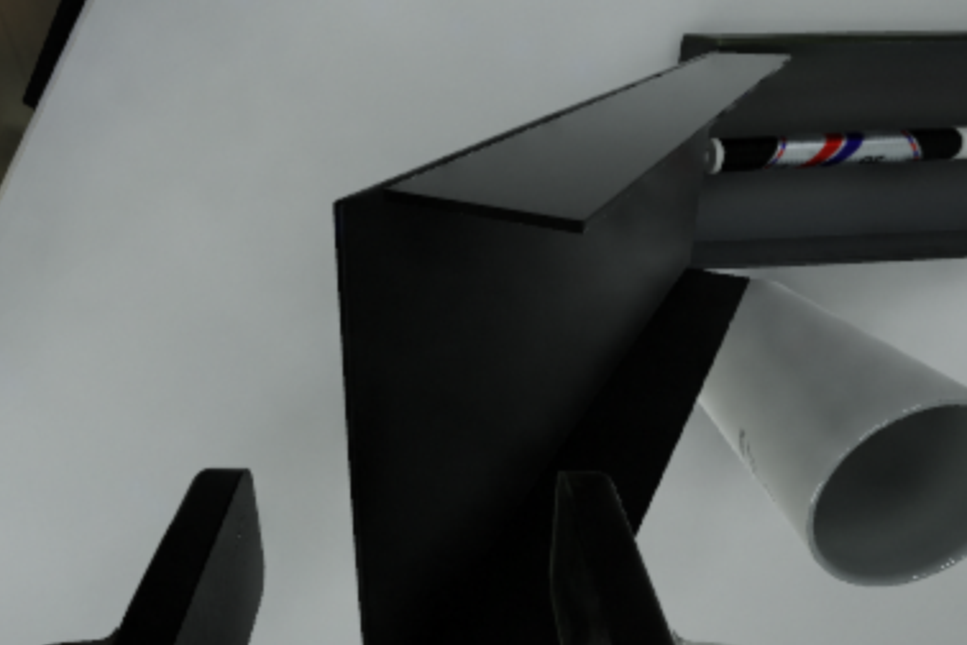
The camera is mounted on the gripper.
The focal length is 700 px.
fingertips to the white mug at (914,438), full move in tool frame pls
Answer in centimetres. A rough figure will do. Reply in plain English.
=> The fingertips will meet the white mug at (914,438) after a gripper-frame move of 21 centimetres to the right, 10 centimetres down and 17 centimetres forward.
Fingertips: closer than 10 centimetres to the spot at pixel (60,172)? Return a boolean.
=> false
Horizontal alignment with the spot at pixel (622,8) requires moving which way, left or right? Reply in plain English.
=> The spot at pixel (622,8) lies to the gripper's right.
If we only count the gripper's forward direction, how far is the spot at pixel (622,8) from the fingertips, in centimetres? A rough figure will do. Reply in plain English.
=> The axial distance from the jaws to the spot at pixel (622,8) is 24 centimetres.
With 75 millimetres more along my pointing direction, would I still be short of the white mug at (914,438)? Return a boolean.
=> true
